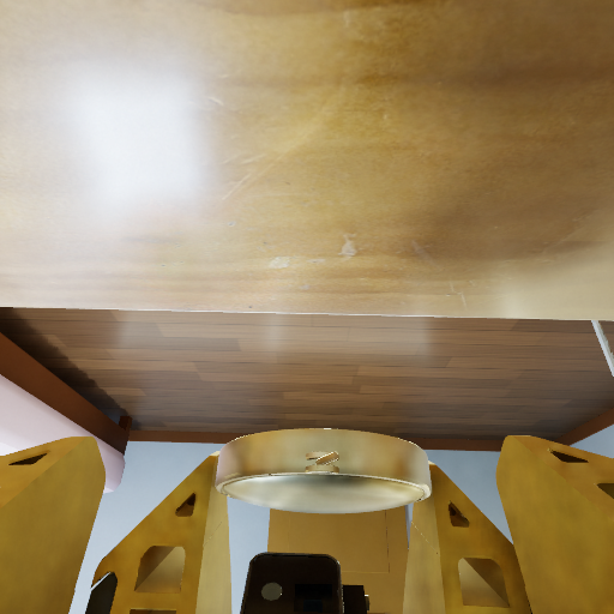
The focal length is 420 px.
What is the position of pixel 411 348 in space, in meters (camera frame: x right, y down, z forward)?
(0.469, 0.185, 1.867)

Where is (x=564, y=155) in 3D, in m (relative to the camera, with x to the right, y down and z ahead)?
(0.085, -0.050, 0.138)

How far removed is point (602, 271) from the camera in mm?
188

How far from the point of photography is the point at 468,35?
108 mm

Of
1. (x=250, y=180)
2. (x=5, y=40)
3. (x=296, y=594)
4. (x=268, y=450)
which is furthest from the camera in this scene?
(x=296, y=594)

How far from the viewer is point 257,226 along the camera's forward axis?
0.558 ft

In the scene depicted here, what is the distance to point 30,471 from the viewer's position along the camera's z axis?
7.2 cm

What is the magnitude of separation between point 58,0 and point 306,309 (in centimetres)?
15.5

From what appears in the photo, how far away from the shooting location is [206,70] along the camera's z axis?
0.118 meters

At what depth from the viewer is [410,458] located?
0.094 meters

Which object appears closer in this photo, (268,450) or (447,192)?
(268,450)

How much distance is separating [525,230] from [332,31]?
4.28 inches

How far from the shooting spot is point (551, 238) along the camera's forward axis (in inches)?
6.73

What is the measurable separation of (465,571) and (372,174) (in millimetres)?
125

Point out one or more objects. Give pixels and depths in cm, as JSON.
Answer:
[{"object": "round gold tin", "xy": [369, 470], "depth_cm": 8.7}]

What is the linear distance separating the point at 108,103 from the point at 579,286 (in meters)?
0.209

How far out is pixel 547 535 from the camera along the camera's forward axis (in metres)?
0.074

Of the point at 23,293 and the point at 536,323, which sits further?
the point at 536,323
